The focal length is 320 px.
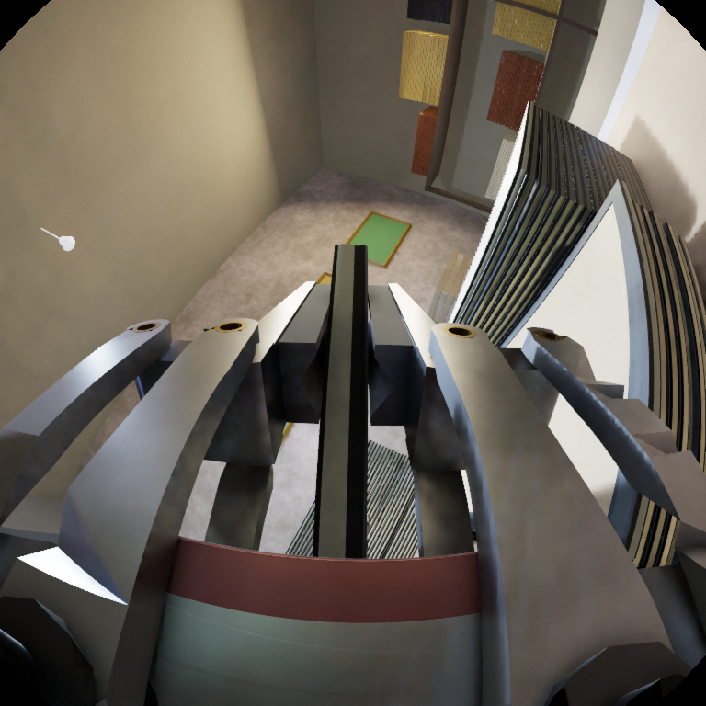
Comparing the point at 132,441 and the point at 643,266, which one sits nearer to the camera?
the point at 132,441

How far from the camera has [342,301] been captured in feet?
0.30

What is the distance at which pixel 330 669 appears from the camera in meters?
0.01

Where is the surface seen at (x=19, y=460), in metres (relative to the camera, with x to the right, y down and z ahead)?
(-0.033, 0.011, 0.018)

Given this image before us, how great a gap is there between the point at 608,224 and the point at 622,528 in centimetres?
25.9

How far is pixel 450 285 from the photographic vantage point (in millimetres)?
1384

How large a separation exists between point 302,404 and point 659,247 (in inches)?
12.40

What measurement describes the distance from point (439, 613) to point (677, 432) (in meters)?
0.21

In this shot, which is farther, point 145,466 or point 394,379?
point 394,379

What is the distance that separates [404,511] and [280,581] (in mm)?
1027

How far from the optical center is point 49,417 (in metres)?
0.02

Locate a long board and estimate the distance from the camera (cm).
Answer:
(332, 540), 5.9 cm

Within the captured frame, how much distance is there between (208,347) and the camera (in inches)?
1.69

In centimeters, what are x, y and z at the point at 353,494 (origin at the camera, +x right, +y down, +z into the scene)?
(0.0, 3.0, 6.5)

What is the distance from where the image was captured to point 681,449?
108 millimetres

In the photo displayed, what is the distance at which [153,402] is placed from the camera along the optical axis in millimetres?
29

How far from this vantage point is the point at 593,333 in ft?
0.66

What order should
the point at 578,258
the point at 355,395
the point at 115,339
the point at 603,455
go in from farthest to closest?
1. the point at 578,258
2. the point at 603,455
3. the point at 355,395
4. the point at 115,339
